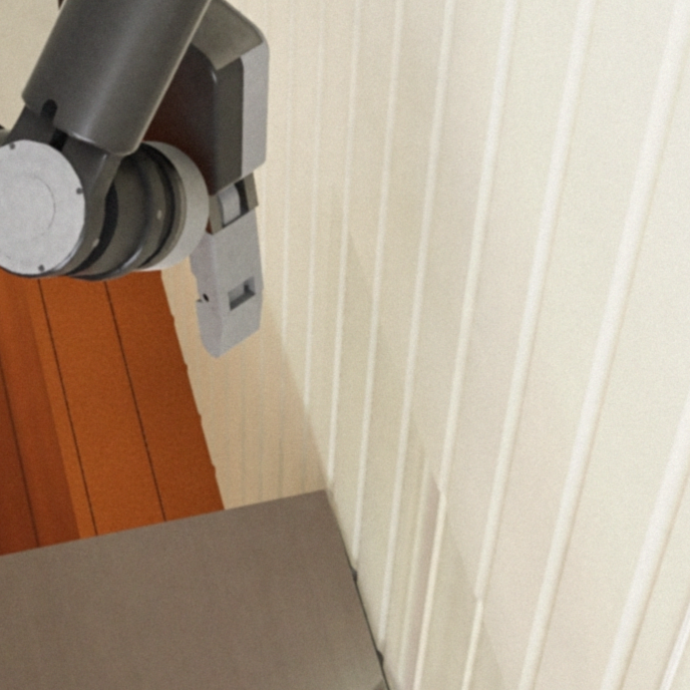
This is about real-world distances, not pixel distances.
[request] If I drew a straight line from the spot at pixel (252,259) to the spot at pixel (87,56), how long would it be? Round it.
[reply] The 3D distance between the spot at pixel (252,259) and the spot at pixel (87,56) comes to 28 centimetres.
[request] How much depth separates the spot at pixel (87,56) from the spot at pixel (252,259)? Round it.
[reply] The distance from the camera to the spot at pixel (252,259) exceeds that to the spot at pixel (87,56) by 26 centimetres.
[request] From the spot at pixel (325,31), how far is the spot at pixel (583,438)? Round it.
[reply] The estimated distance from the spot at pixel (583,438) to the spot at pixel (325,31) is 54 centimetres.
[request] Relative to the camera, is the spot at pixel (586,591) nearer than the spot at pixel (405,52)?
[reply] yes
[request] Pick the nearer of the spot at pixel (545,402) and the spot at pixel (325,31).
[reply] The nearer to the camera, of the spot at pixel (545,402) and the spot at pixel (325,31), is the spot at pixel (545,402).
